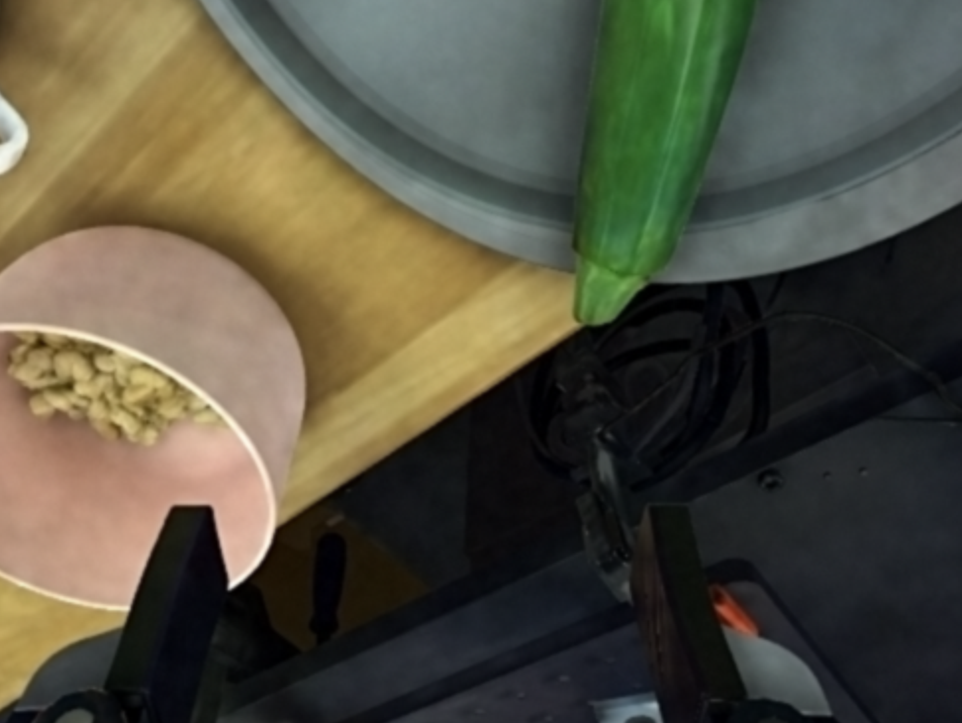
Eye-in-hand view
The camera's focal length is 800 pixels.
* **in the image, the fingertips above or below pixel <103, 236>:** below
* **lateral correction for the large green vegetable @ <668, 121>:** right
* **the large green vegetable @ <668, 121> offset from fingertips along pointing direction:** 11.8 centimeters
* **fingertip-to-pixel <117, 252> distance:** 16.5 centimeters
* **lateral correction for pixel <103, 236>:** left by 11.2 centimeters
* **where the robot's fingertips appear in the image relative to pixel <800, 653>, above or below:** above
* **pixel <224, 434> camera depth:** 35.0 centimeters
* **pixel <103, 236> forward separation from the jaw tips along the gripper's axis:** 13.8 centimeters
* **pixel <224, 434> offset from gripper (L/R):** left by 9.4 centimeters
